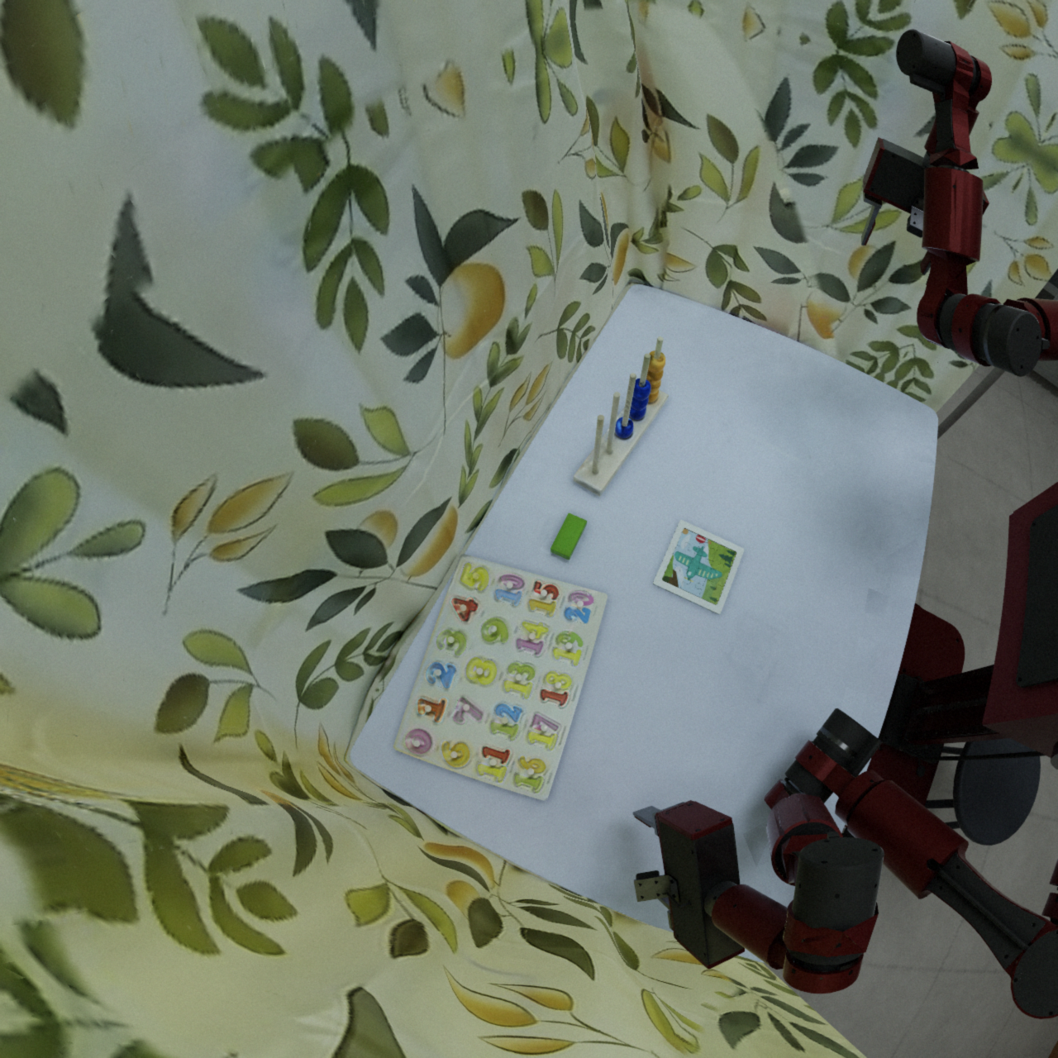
Would the number peg puzzle board at 511,652 go between two walls 50 cm apart? Yes.
Find the depth of the jigsaw puzzle board at 718,607. 69.0 cm.
How far from the camera would you say the number peg puzzle board at 511,652 is? 68.2 cm.
